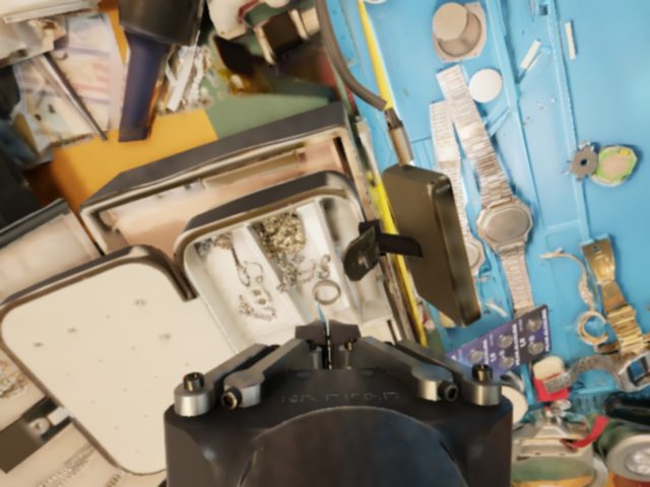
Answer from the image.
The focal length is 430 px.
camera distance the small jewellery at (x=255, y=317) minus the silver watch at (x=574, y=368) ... -8 centimetres.
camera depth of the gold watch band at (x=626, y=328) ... 33 centimetres.
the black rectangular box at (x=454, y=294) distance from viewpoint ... 19 centimetres.
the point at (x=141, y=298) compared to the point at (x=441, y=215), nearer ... The point at (x=441, y=215).
